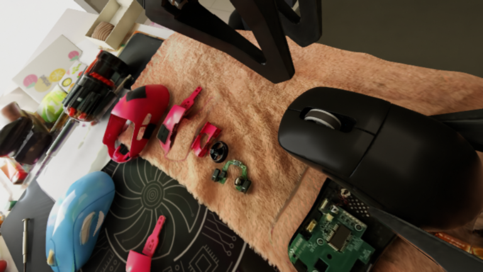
What's the minimum gripper opening that fits around the pink mouse shell @ 136,102 in cm? Return JSON. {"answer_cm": 5.7}
real length of the pink mouse shell @ 136,102 in cm? Return JSON. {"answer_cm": 11.7}
Pick the farther one: the black cover @ 334,101 or the pink mouse shell @ 136,102. Return JSON. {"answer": "pink mouse shell"}
